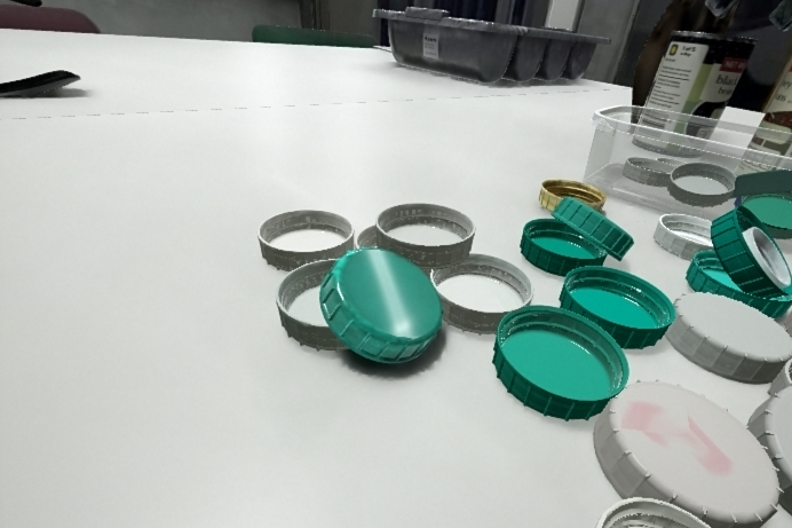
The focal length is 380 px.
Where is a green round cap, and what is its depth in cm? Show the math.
Position in the image: (388, 330)
Opposite edges: (330, 270), (431, 341)
Apparent size = sqrt((431 - 330)^2 + (341 - 270)^2) = 123 px
Physical size: about 3.8 cm
Distance from the camera = focal length * physical size / apparent size = 380 * 3.8 / 123 = 11.7 cm
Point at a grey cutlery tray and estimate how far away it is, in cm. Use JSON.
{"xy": [551, 50], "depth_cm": 85.0}
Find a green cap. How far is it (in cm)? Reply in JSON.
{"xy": [572, 369], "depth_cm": 12.6}
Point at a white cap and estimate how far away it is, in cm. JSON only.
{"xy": [638, 456], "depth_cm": 9.0}
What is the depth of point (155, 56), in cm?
61.6
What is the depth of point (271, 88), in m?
0.49
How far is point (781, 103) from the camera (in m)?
0.31
